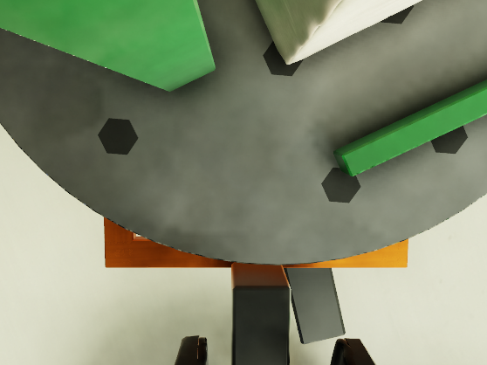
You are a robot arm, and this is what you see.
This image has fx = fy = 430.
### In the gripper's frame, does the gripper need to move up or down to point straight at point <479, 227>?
down

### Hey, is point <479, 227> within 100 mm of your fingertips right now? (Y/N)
N

